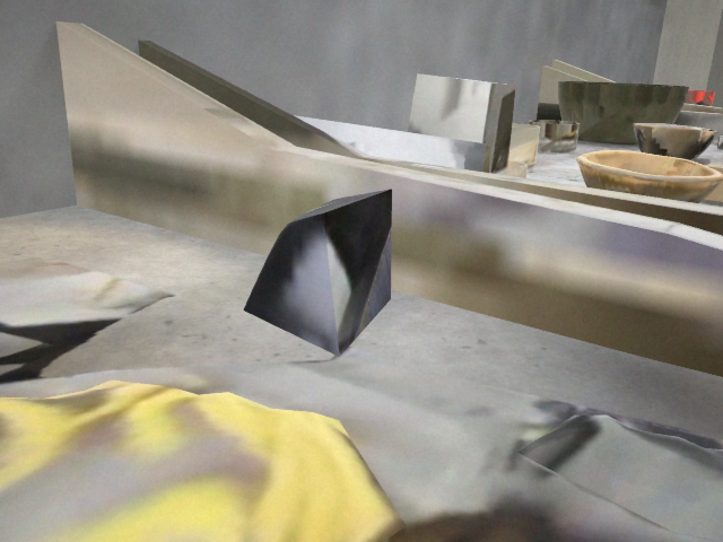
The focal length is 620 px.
Input: Between point [353, 337] and point [495, 114], which is further from where the shot was taken?
A: point [353, 337] B: point [495, 114]
Output: B
Input: Checking: how far is point [322, 540] from my camera right now?
A: 3 centimetres B: 7 centimetres C: 13 centimetres
Output: C
Input: Which object, point [372, 134] or point [376, 224], has more distance to the camera?
A: point [372, 134] B: point [376, 224]
Output: A
Input: depth of point [245, 448]
A: 24 centimetres B: 14 centimetres
Output: B
Input: Looking at this photo, what's the depth of point [254, 431]?
A: 24 centimetres B: 15 centimetres
Output: B
Input: How far are point [495, 114] and point [372, 134] from each other?
A: 12 centimetres B: 8 centimetres C: 5 centimetres D: 19 centimetres
Output: B
